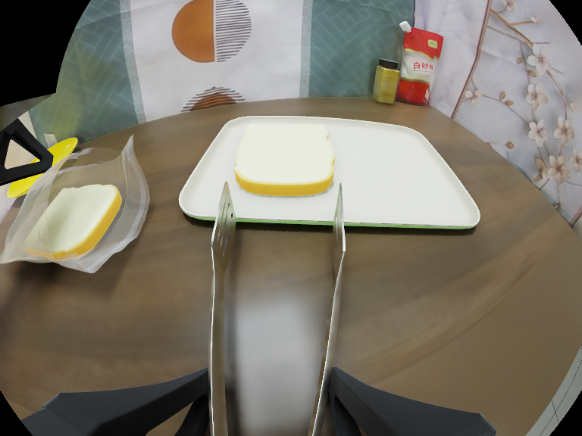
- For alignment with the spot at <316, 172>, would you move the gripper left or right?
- right
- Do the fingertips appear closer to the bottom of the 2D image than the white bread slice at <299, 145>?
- yes
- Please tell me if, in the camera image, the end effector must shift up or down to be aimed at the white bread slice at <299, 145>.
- up
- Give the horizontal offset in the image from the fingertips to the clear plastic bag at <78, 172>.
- left: 29.1 centimetres
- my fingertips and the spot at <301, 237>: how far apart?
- roughly 11.3 centimetres
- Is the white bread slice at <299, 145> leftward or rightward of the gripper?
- right
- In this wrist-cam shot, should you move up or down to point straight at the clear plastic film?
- up
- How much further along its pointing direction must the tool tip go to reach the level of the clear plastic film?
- roughly 9.2 centimetres
